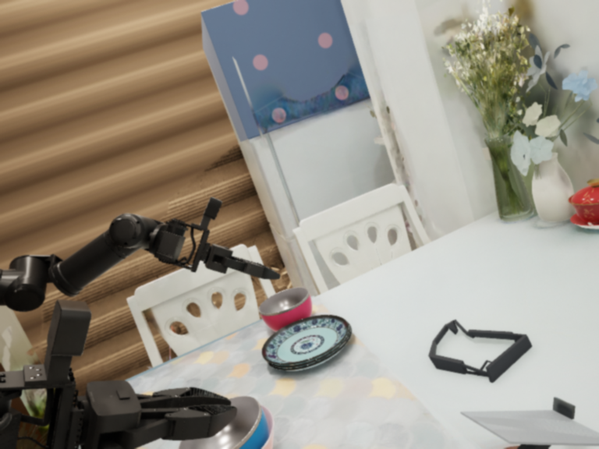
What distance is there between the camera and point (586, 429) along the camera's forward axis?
45.1 cm

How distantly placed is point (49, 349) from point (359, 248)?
0.977 meters

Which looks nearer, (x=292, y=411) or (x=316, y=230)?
(x=292, y=411)

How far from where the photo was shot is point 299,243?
1269mm

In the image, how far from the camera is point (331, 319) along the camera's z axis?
92.5 centimetres

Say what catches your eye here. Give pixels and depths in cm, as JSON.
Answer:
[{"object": "blue floral plate", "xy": [327, 329], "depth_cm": 90.9}, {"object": "red bowl", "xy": [279, 303], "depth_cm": 106.7}, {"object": "green glass vase", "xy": [512, 210], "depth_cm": 114.3}, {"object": "phone stand", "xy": [519, 424], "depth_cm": 45.5}, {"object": "white chair", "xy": [326, 226], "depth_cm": 129.0}]

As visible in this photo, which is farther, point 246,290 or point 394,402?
point 246,290

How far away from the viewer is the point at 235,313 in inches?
48.55

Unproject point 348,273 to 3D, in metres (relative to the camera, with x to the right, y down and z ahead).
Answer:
(0.143, 0.145, 1.288)

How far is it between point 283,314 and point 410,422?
0.407m

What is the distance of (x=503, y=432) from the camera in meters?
0.439

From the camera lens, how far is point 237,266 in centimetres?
99.9

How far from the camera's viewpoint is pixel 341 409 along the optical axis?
0.675 meters

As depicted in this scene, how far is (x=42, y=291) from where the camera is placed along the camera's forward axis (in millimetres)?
942

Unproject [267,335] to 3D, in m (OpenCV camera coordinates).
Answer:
(-0.075, 0.256, 1.013)

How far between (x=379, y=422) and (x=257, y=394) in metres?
0.259

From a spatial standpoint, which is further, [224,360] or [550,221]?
[550,221]

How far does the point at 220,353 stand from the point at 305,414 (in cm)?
36.7
